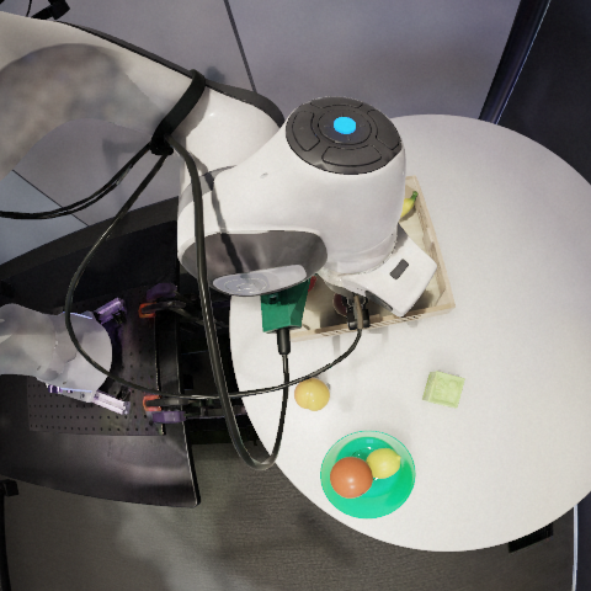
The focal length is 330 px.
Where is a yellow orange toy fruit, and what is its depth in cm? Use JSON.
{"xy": [317, 400], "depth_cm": 53.1}
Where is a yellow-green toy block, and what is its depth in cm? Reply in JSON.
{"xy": [443, 387], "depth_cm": 52.6}
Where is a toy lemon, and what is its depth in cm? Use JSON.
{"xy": [384, 468], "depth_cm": 49.0}
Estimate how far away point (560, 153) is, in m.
1.008
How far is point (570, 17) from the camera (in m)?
0.651
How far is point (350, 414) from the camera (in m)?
0.572
